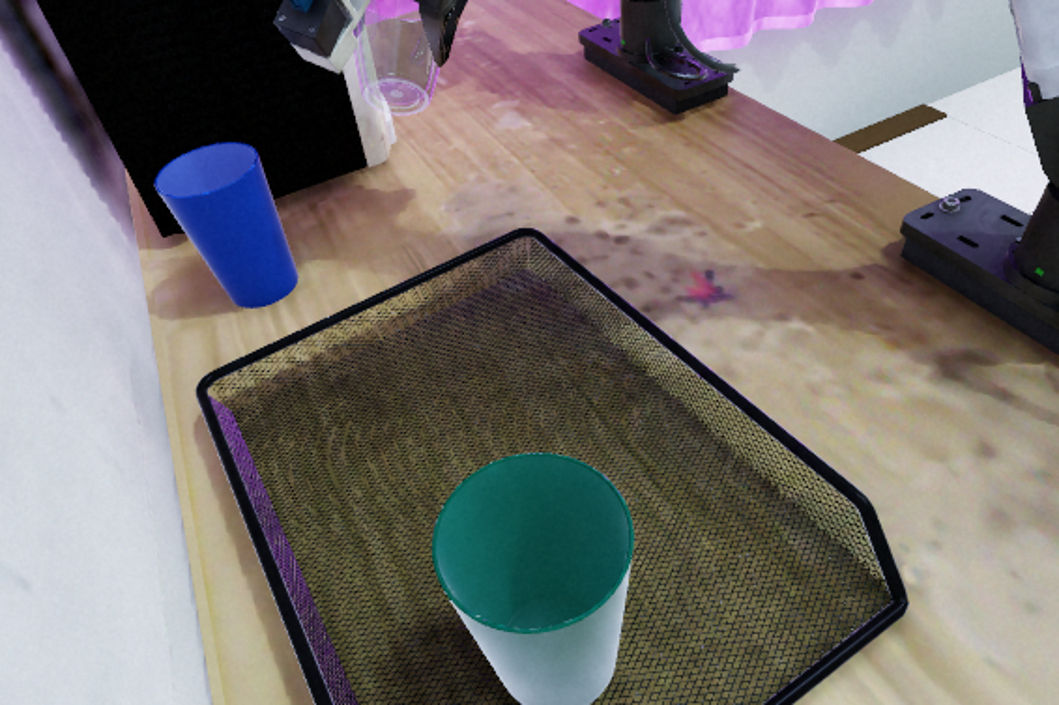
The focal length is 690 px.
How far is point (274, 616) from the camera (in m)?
0.373
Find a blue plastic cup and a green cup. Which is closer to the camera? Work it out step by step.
Blue plastic cup: at (204, 176), depth ≈ 53.8 cm
Green cup: at (562, 618), depth ≈ 34.4 cm
Comparison: 34.4 < 53.8
Closer: green cup
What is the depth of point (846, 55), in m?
1.734
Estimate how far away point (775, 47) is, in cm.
162.1
